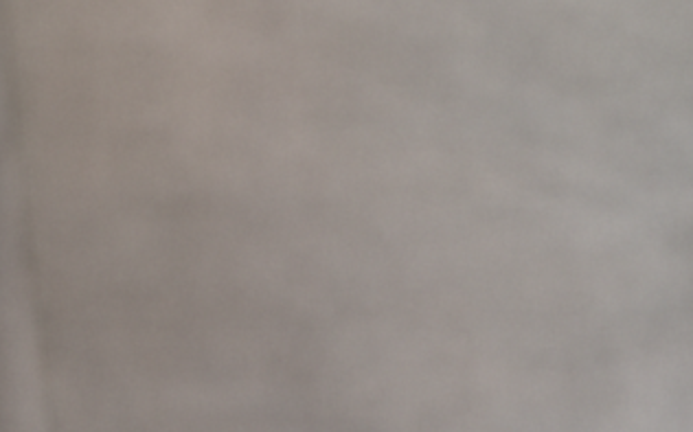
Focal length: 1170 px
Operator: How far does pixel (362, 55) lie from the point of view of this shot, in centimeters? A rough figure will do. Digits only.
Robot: 10
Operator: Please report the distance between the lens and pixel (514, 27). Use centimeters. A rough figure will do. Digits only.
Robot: 10
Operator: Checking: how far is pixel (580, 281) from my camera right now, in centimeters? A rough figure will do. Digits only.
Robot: 10
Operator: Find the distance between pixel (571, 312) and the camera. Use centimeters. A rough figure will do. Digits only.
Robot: 10
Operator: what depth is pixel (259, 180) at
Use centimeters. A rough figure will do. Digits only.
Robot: 10
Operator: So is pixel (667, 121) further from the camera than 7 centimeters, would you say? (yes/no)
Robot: Yes.
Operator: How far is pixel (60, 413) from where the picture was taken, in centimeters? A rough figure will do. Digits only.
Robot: 11
